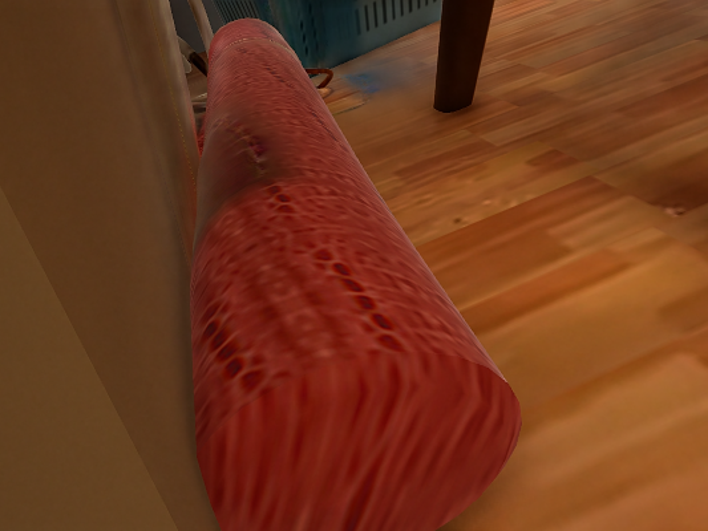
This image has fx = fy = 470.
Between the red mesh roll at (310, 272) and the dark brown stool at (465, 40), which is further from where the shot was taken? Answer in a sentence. It would be the dark brown stool.
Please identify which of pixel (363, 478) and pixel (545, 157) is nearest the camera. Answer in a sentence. Pixel (363, 478) sits closer.
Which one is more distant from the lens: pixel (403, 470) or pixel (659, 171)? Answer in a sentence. It's pixel (659, 171).
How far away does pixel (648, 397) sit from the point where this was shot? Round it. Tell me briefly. Somewhere near 18 cm.
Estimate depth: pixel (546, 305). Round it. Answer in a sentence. Pixel (546, 305) sits about 22 cm away.
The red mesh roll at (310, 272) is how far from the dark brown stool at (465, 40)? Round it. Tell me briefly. 31 cm
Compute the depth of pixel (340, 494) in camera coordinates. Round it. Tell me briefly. Depth: 12 cm.
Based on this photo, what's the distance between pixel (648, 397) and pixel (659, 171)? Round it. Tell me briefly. About 16 cm.
